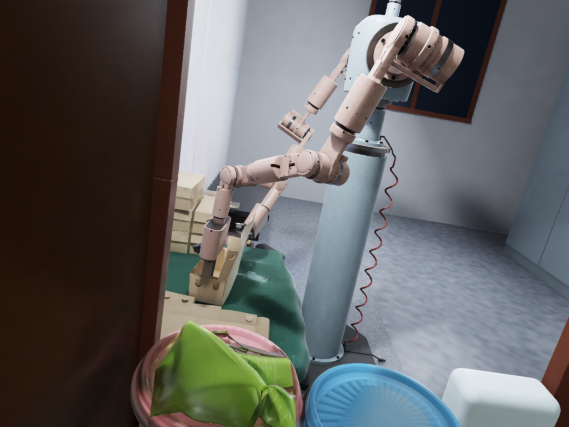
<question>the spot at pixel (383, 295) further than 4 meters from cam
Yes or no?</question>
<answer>no</answer>
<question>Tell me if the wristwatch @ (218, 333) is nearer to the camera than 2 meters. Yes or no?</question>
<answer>yes</answer>
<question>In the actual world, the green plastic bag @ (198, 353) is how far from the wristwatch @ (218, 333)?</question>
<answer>0.09 meters</answer>
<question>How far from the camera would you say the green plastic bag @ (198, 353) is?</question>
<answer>0.71 meters</answer>
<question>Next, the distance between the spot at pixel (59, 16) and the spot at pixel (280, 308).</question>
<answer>1.07 meters</answer>
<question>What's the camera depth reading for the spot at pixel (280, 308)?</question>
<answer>1.33 meters</answer>
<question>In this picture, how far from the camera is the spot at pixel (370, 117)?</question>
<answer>1.29 meters</answer>
